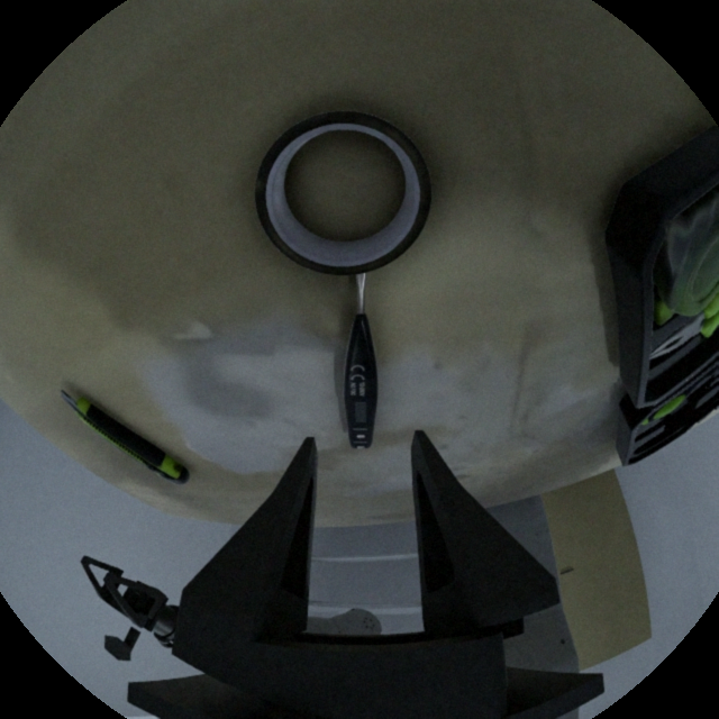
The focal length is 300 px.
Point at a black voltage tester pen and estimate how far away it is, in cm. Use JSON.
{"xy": [355, 409], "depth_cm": 15.1}
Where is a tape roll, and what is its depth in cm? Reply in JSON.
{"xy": [299, 238], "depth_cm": 8.8}
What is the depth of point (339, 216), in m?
0.093
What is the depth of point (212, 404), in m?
0.172
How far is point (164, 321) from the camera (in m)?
0.124
